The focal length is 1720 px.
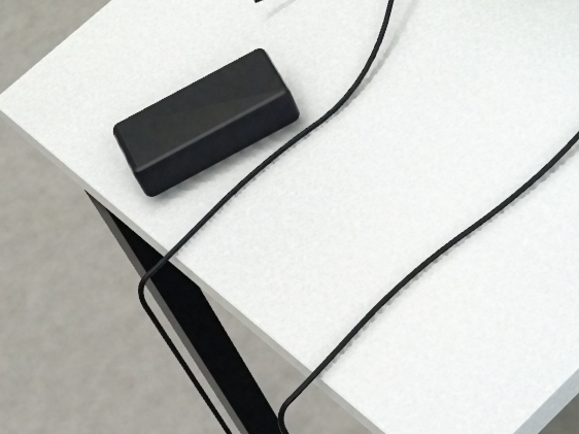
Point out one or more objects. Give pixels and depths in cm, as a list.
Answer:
- black rectangular box (198, 113): 125.9 cm

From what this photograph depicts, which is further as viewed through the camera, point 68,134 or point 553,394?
point 68,134

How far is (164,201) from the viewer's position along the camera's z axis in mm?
1264

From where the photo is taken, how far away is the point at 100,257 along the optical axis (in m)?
2.127

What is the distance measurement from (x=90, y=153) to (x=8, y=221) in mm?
918

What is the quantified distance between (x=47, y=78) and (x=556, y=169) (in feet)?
1.424

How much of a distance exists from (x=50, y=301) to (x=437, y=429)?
43.07 inches

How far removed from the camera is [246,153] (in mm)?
1269

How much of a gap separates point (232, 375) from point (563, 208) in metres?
0.594

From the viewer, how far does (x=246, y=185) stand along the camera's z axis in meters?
1.250

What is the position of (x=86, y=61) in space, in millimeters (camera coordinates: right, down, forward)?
(-163, -125, 1376)

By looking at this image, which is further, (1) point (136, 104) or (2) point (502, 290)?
(1) point (136, 104)

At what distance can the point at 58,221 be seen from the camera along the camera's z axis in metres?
2.183

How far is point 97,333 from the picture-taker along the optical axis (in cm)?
205.8

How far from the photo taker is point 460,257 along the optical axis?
1.158 m

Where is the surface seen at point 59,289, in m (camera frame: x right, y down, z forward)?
(-0.284, 0.089, 2.116)

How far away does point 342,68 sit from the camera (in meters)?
1.290

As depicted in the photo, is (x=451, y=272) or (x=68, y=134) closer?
(x=451, y=272)
